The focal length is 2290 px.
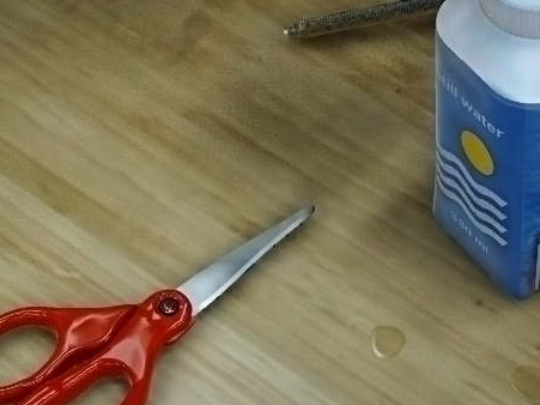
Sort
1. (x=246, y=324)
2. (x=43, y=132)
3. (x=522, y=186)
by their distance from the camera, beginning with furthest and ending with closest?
(x=43, y=132)
(x=246, y=324)
(x=522, y=186)

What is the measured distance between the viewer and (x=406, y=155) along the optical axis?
0.916 meters

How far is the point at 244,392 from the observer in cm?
85.4

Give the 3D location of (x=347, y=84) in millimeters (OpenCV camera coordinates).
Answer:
(32, -48, 940)

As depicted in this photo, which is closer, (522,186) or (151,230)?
(522,186)

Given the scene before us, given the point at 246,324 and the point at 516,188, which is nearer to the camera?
the point at 516,188

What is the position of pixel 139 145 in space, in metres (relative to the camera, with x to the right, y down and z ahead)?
(-0.053, -0.023, 0.928)

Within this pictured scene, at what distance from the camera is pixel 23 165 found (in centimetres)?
92.6

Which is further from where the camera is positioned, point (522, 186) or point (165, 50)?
point (165, 50)

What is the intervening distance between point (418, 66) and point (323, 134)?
0.052 metres

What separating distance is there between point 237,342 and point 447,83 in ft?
0.437

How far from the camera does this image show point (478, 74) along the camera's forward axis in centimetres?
78.7

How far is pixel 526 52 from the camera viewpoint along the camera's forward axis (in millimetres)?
775

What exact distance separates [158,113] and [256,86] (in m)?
0.042

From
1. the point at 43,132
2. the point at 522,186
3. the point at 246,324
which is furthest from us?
the point at 43,132

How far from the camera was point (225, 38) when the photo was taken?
959mm

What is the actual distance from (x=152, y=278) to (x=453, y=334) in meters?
0.119

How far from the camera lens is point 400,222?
2.941 feet

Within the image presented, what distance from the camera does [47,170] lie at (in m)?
0.924

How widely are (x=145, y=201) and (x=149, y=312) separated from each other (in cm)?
6.3

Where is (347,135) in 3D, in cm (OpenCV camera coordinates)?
(3.1, -2.7, 92.4)

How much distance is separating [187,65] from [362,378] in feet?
0.560

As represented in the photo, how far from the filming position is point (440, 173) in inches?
33.88
